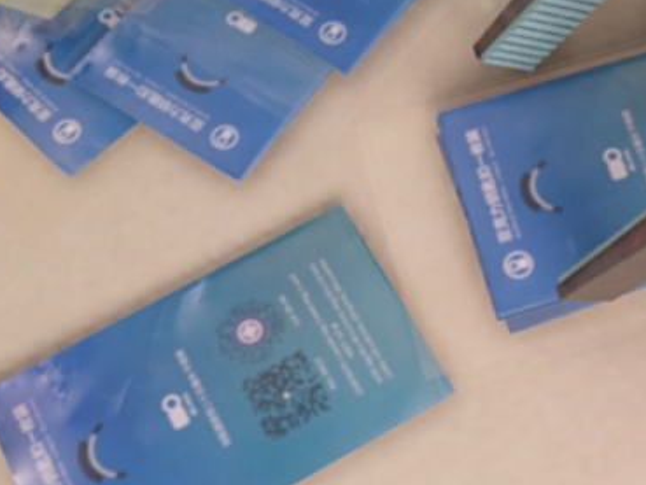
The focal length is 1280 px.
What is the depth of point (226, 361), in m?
0.422
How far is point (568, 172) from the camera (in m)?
0.438
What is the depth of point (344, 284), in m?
0.433
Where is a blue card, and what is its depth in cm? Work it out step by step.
Location: (126, 84)
Edge pixels: (117, 196), (202, 68)
Size in the image = sqrt((202 - 117)^2 + (196 - 68)^2) = 154 px
Real size: about 5.8 cm
Distance = focal length * real size / size in the image = 1280 * 5.8 / 154 = 48.2 cm
